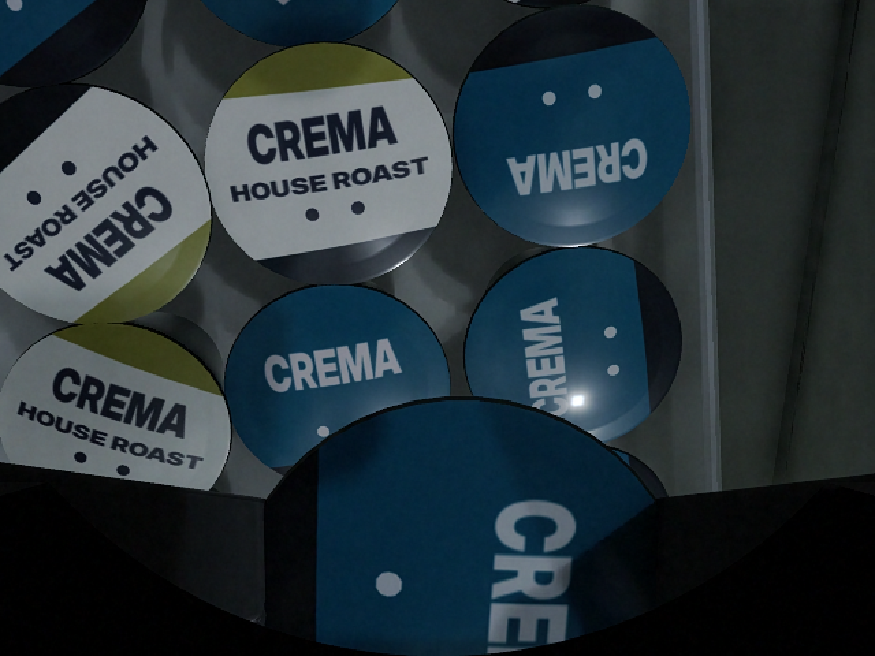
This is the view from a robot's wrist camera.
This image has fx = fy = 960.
[INFO] the blue capsule at 600,371 left/right of gripper: right
[INFO] the white capsule at 75,193 vertical alignment error from the tool axis, hand camera: 36mm up
[INFO] L/R of the white capsule at 75,193 w.r.t. gripper: left
[INFO] axial distance tip to the blue capsule at 600,371: 76mm
[INFO] remaining gripper advance to the white capsule at 75,193: 58mm
